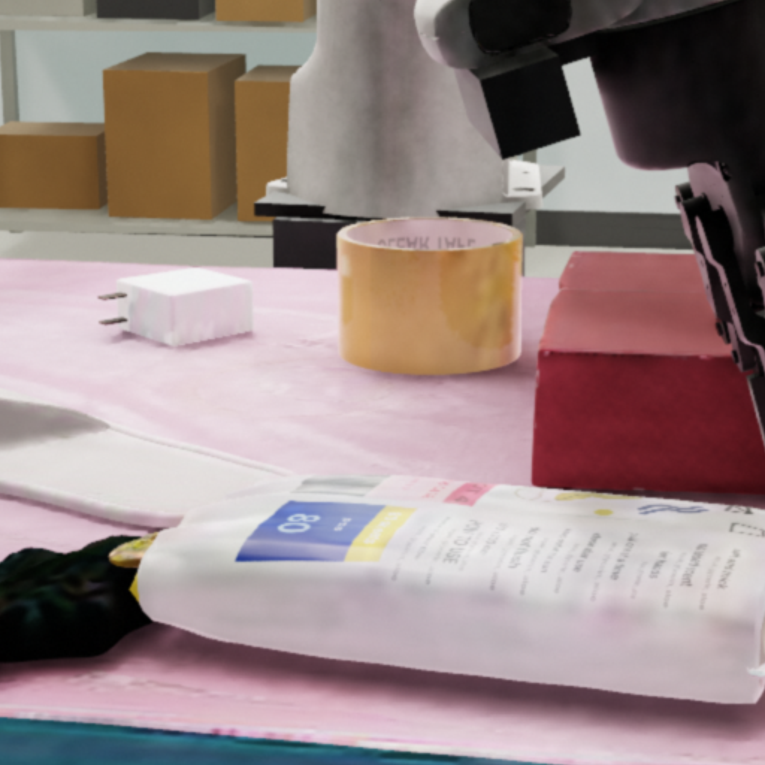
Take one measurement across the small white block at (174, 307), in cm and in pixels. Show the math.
Physical span ≈ 6.8 cm
Endpoints: (118, 316), (252, 297)
Span in the image = √((252 - 118)² + (316 - 297)²) = 135 px
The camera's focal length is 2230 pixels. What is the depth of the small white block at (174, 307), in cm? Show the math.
Distance from the camera = focal length · physical span / span in the image = 2230 · 6.8 / 135 = 112.3 cm
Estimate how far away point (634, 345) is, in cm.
85.3
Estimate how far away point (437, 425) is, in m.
0.954
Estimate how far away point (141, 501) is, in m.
0.832
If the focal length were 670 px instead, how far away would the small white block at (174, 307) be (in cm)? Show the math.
Distance from the camera = focal length · physical span / span in the image = 670 · 6.8 / 135 = 33.7 cm
